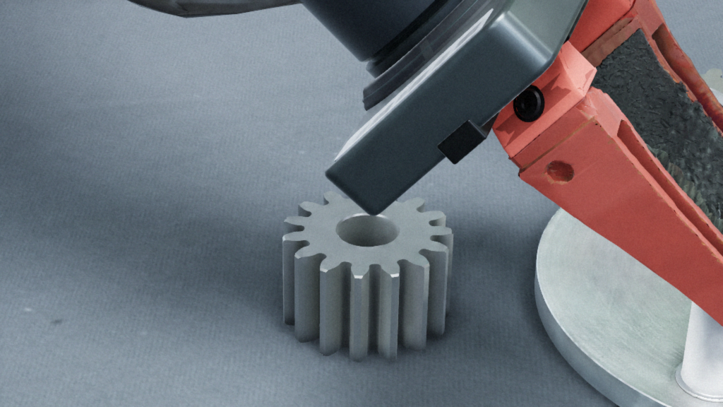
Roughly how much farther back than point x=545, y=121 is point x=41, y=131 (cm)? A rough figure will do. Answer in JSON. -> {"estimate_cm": 17}
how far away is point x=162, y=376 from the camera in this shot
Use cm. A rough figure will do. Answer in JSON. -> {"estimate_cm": 38}
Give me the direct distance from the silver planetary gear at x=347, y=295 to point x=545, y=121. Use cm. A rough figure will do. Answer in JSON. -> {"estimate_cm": 9}
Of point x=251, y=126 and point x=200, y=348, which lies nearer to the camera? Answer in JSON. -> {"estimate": "point x=200, y=348"}
